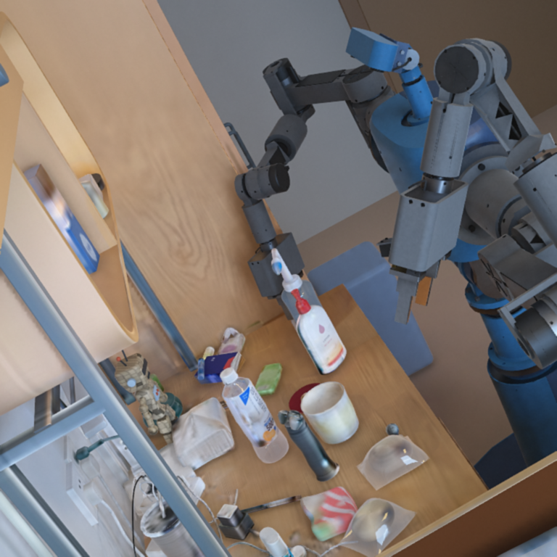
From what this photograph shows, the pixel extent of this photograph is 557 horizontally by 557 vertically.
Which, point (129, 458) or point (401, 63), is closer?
point (401, 63)

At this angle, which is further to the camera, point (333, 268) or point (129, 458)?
point (333, 268)

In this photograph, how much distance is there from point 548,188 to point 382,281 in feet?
6.087

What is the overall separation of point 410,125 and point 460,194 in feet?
1.590

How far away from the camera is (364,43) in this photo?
5.000ft

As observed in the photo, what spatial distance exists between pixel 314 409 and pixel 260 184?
476 mm

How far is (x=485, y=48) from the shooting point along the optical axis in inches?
42.95

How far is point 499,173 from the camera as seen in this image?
4.739 ft

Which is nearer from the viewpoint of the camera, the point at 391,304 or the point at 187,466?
the point at 187,466

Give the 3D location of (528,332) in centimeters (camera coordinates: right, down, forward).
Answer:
(27.7, 6.0, 105.6)

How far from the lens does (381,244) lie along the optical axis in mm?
1172

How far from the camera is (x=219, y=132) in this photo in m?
2.002

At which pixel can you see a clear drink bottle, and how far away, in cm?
(262, 428), 172.5 cm

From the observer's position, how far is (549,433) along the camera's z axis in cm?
185.4

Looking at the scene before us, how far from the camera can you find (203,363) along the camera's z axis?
2.116 meters

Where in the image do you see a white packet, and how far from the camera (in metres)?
(201, 440), 1.838 metres

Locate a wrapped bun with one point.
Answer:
[397, 460]

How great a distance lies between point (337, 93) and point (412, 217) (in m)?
0.986

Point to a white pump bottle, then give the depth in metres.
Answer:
(312, 331), 1.876 metres

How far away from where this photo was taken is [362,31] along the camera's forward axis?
5.159 ft

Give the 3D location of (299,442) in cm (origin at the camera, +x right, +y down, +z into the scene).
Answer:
(3.6, 27.9, 161.9)
